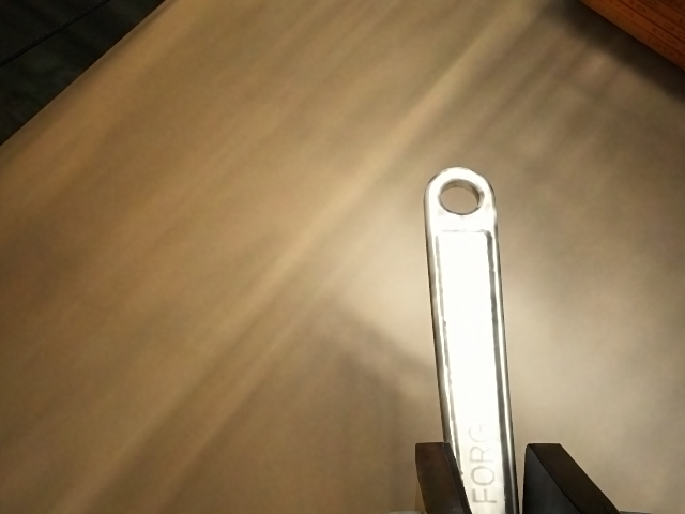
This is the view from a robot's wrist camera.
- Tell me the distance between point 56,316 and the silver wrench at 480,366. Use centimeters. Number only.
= 14.5
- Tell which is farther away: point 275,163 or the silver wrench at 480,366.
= point 275,163
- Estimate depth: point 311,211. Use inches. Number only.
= 10.6
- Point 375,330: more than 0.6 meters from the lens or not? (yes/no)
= no
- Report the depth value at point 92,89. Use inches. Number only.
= 11.4
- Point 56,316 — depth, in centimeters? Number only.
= 25.1
